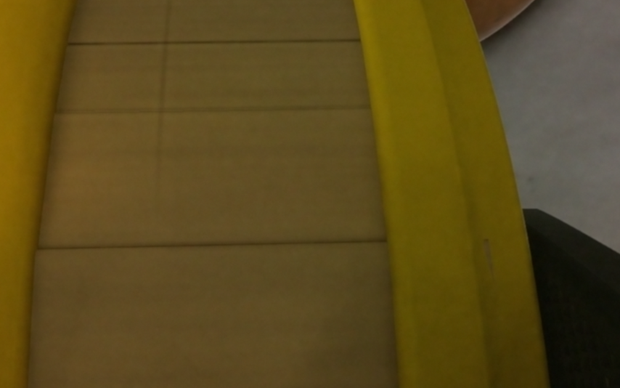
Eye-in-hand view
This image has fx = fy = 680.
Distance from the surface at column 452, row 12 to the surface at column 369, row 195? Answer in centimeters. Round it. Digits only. 3
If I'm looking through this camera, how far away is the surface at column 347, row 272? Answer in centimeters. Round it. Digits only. 7
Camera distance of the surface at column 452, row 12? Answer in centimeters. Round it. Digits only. 9
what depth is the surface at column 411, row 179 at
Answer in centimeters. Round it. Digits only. 7
